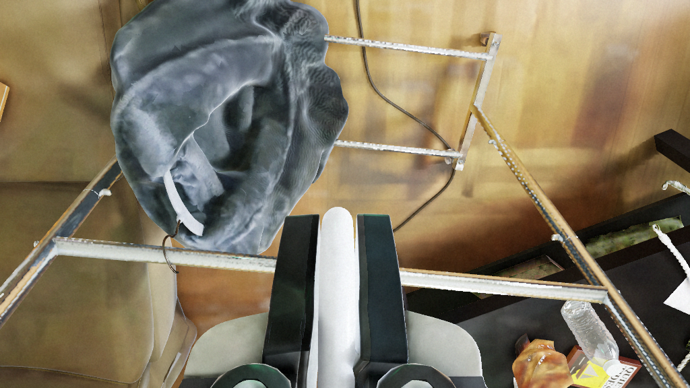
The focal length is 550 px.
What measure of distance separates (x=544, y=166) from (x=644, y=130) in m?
0.283

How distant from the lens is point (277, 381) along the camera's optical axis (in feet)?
0.250

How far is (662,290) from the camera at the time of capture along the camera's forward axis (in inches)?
48.22

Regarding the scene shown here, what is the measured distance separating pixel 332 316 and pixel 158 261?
2.010 ft

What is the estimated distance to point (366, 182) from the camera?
1561mm

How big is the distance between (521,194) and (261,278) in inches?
32.32

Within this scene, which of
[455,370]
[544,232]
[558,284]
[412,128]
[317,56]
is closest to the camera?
[455,370]

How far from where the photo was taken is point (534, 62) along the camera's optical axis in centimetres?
142.6

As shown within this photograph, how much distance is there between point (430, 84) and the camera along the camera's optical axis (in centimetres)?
144.2

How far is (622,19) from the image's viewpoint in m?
1.387

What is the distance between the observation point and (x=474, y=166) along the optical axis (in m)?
1.551

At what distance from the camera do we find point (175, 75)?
746mm

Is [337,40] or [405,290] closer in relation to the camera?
[337,40]

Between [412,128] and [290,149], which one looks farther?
[412,128]

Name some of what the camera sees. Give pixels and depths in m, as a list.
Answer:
- white rope (662,237): 1.137 m
- dark grey garment (227,77): 0.854 m
- metal clothes rack (662,371): 0.586 m
- clear water bottle (594,329): 1.126 m

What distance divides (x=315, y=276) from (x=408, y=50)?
1268 millimetres

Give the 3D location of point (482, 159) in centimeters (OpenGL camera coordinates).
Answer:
(38.6, 9.8, -154.3)

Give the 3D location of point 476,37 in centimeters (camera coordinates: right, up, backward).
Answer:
(33.5, 39.8, -139.3)
